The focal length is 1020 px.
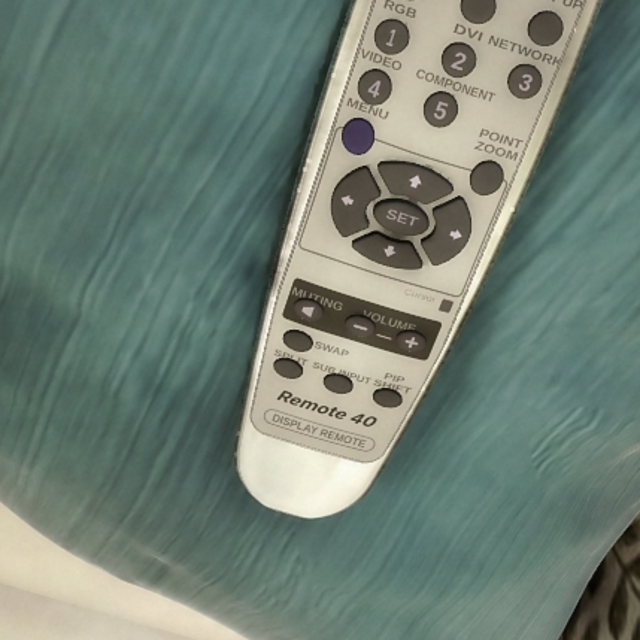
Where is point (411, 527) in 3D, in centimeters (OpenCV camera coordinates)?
(2.5, 5.6, 27.6)

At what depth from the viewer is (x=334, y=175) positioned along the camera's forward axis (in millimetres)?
211

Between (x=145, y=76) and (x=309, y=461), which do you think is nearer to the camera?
(x=145, y=76)

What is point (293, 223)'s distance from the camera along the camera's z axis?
217 millimetres

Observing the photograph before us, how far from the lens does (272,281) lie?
0.736 feet

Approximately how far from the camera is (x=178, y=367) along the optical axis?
0.25 metres

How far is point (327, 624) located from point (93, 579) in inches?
13.39

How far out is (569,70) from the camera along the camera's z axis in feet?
0.66

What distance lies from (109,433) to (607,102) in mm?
146

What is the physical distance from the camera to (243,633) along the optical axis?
0.33 metres

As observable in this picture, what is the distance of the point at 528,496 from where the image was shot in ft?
0.92

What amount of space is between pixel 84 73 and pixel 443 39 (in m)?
0.08

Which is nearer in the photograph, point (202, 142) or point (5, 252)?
point (202, 142)

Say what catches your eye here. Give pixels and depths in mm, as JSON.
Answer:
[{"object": "grey remote", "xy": [396, 240], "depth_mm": 215}]

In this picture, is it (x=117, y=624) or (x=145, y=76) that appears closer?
(x=145, y=76)

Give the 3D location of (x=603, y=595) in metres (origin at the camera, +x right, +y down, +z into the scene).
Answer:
(0.102, 0.099, 0.369)

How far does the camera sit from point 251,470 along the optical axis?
0.25 meters

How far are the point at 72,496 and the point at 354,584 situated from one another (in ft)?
0.27
